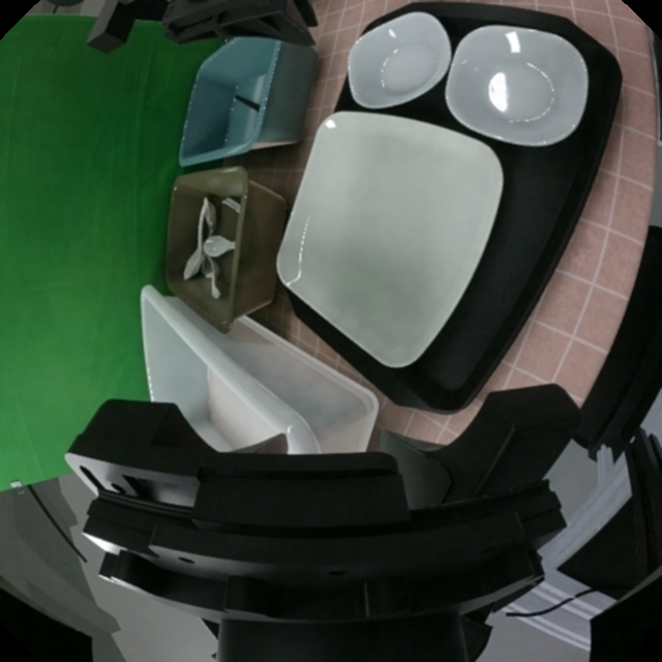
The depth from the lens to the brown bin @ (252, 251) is 39 centimetres.
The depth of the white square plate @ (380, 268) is 31 centimetres.
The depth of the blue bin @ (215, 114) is 47 centimetres.
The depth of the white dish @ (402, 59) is 24 centimetres.
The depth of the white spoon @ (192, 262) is 58 centimetres.
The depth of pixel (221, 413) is 66 centimetres.
